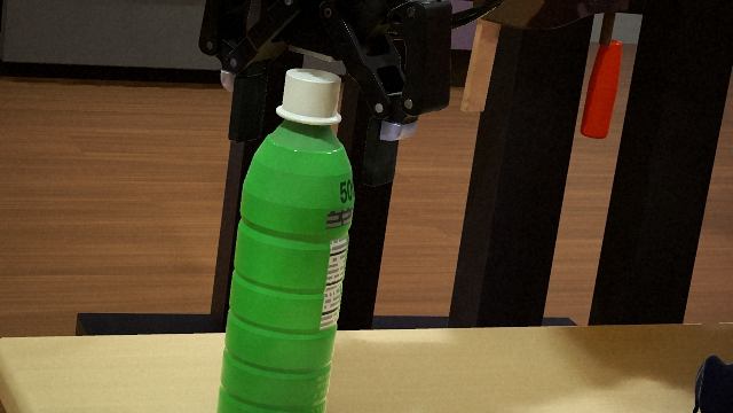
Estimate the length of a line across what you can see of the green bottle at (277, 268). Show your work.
Actual span ≈ 6.1 cm
Endpoints: (233, 263), (343, 276)
Span in the image = sqrt((343 - 233)^2 + (276 - 263)^2) = 111 px
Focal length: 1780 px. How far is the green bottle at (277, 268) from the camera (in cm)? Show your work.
Distance = focal length * actual span / span in the image = 1780 * 6.1 / 111 = 97.8 cm
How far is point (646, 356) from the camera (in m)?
1.238
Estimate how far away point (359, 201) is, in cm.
216.8
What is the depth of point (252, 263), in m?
0.967
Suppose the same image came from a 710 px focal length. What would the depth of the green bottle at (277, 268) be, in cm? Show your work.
Distance = focal length * actual span / span in the image = 710 * 6.1 / 111 = 39.0 cm
